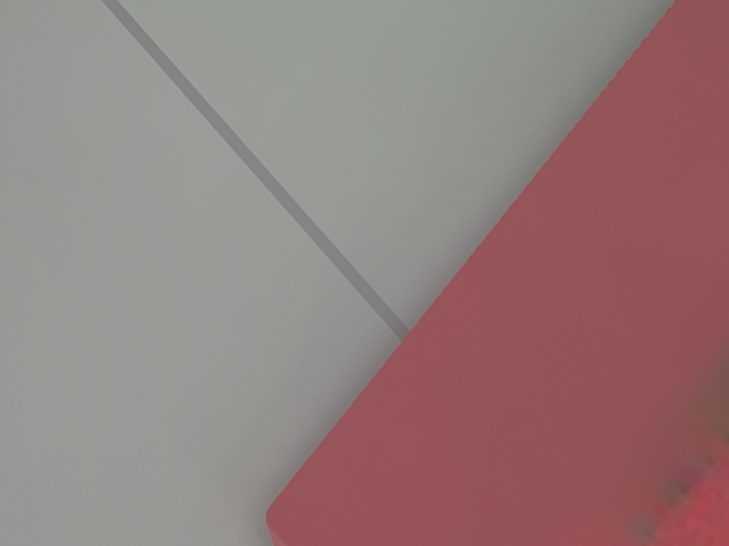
- the point at (679, 521) depth value (metres): 0.65
- depth reading for the red wedge-shaped container located at (656, 336) (metres): 0.67
- d(the red wedge-shaped container located at (656, 336), the point at (636, 414)) (metres): 0.02
- depth to the point at (715, 296) (metres): 0.67
- lens-to-point at (636, 414) distance (metres): 0.66
